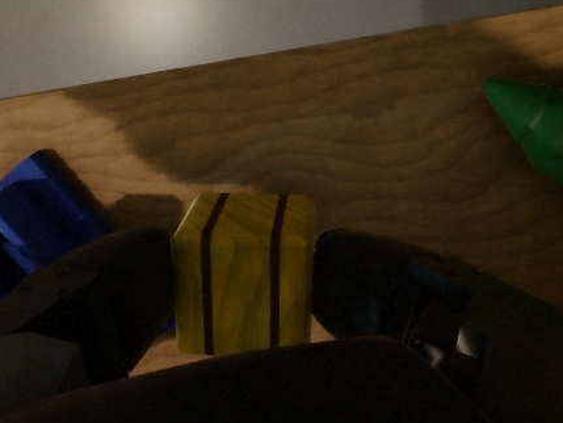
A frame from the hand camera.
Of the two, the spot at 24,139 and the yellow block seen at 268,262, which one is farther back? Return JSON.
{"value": "spot at 24,139"}
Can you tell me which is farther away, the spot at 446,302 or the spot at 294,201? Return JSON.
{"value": "spot at 294,201"}
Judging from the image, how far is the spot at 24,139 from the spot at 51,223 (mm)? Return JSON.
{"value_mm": 27}
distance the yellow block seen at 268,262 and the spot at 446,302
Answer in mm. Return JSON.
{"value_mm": 39}
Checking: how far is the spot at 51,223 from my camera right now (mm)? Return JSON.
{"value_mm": 184}
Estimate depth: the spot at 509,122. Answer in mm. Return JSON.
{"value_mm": 160}
